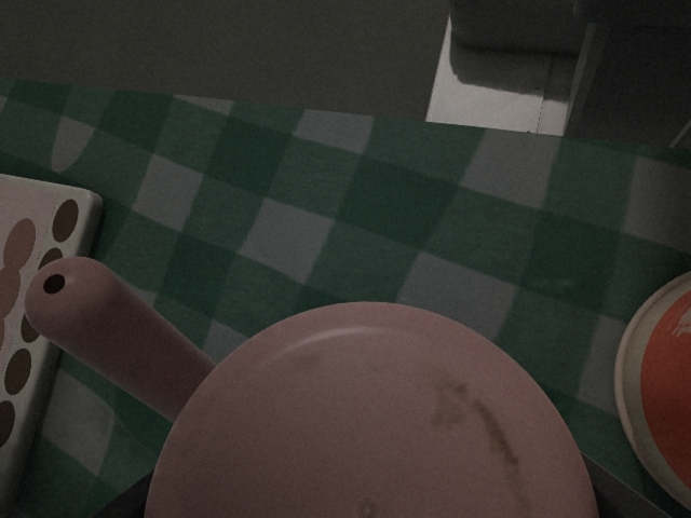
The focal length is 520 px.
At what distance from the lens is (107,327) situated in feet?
0.32

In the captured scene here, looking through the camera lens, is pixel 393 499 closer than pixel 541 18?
Yes

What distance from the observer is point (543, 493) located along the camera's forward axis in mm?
74

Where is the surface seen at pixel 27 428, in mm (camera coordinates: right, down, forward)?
(-146, 78, 238)

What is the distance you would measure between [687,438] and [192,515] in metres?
0.13

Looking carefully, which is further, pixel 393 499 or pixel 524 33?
pixel 524 33

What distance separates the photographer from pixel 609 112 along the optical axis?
1.813ft

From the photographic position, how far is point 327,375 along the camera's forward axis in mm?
84

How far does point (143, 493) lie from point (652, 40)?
494 millimetres

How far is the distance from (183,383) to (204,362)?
0.01 meters

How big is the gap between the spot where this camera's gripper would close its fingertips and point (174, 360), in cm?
5.3

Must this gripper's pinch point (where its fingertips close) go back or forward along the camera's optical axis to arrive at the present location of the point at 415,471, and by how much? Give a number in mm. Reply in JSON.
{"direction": "back", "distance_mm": 32}

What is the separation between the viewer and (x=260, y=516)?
0.245 ft

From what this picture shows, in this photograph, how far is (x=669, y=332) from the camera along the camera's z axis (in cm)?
15.5

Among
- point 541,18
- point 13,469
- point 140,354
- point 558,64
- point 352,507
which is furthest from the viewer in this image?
point 558,64

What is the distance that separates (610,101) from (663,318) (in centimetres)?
44.2

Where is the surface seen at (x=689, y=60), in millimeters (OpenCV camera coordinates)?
(292, -168, 440)

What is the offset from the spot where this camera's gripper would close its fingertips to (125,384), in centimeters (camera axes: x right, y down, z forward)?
(-5.6, -1.4, 1.3)

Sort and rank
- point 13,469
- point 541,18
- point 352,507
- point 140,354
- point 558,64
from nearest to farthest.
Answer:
point 352,507
point 140,354
point 13,469
point 541,18
point 558,64

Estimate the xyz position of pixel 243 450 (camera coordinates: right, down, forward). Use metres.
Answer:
(-0.016, 0.029, 0.079)

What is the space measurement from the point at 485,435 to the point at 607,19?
41.3cm

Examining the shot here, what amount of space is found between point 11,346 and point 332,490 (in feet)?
0.76

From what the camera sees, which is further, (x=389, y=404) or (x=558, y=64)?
(x=558, y=64)

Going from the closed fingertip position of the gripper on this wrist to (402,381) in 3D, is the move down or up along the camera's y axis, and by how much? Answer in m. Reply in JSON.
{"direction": "up", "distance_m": 0.024}

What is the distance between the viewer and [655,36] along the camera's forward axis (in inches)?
16.51

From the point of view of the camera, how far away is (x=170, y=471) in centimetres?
7.9

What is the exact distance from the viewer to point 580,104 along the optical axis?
1.825 feet
